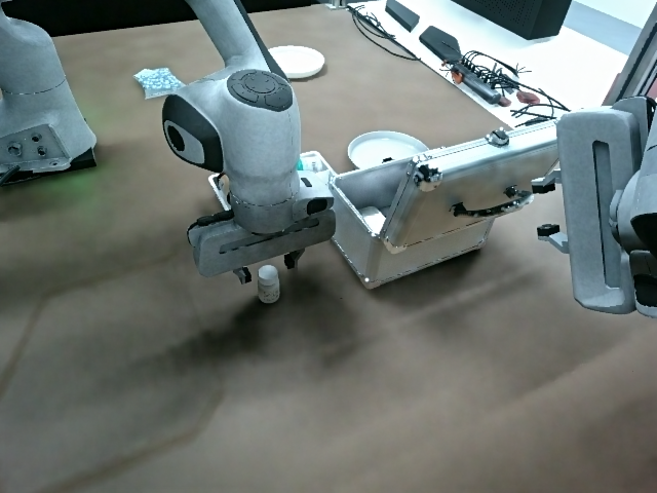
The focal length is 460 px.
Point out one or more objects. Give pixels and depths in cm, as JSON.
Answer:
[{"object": "dark grey hub", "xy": [482, 87], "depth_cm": 123.1}, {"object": "small white bottle", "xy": [268, 297], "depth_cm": 70.5}, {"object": "dark grey box", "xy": [432, 39], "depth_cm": 149.8}, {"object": "silver case", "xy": [421, 226], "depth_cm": 60.4}]

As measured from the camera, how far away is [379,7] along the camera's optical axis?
1743 mm

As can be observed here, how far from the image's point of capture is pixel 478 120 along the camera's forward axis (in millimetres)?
1166

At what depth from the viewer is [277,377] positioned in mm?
630

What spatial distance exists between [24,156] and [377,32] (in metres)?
1.148

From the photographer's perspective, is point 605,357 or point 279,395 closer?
point 279,395

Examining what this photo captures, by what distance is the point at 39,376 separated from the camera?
1.996ft

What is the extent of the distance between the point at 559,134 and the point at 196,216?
62.3 centimetres

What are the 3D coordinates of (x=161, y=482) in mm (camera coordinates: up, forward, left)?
(-271, 528, 192)

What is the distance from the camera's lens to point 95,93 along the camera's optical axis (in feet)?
3.781

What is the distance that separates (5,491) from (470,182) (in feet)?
2.100

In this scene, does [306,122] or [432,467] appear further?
[306,122]

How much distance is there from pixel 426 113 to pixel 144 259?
2.564 feet

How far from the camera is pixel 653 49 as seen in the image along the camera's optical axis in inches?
30.43

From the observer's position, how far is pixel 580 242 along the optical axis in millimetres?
460

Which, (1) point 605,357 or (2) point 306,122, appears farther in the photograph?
(2) point 306,122

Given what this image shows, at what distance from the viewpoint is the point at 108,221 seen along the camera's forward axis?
82.9 centimetres

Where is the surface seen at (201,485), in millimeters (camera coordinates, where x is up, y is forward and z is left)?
(-275, 529, 146)
